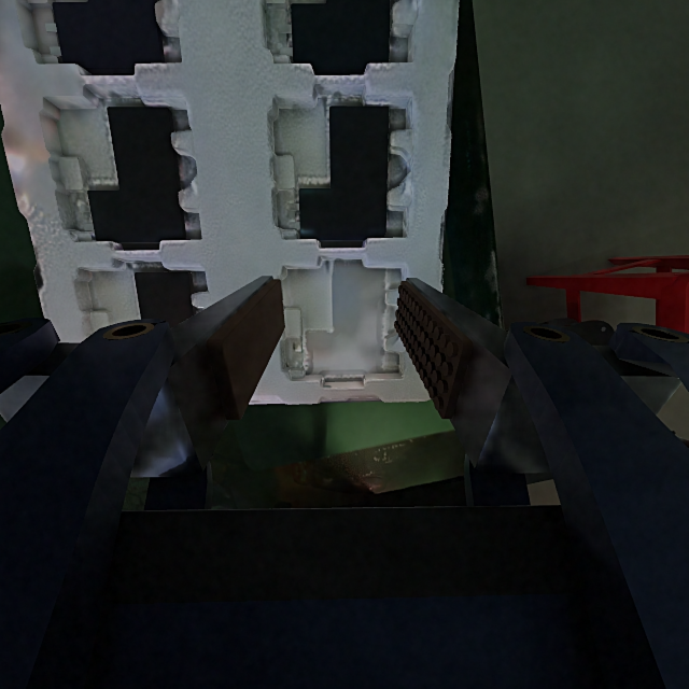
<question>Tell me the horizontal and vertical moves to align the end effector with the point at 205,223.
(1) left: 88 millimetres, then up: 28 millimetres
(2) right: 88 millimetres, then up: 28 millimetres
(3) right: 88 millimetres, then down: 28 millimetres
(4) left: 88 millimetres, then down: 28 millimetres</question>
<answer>1</answer>
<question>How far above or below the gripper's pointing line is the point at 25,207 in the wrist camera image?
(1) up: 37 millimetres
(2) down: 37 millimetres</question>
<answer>1</answer>
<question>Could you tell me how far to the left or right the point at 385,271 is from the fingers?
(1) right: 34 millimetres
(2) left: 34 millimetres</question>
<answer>1</answer>
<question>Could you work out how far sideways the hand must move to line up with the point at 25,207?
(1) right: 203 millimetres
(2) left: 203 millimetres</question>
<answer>2</answer>
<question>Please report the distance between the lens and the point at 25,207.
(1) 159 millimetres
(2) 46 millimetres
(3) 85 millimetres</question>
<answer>1</answer>
